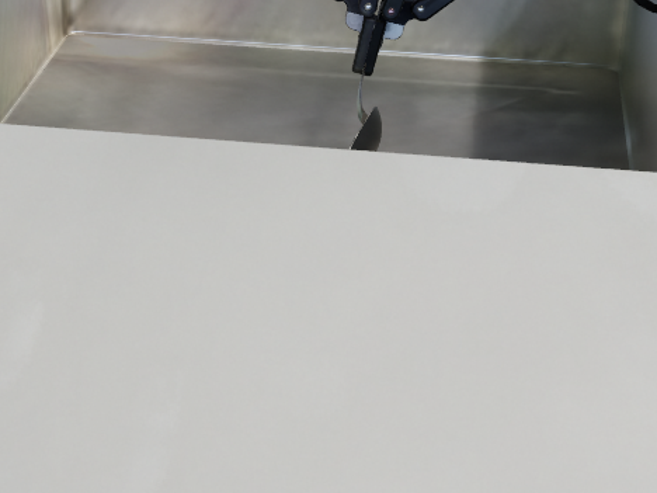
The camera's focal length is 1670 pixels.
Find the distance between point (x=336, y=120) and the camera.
1156 mm
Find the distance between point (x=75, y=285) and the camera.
572 mm
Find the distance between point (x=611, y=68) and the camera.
1253 mm
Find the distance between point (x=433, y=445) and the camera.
494 mm
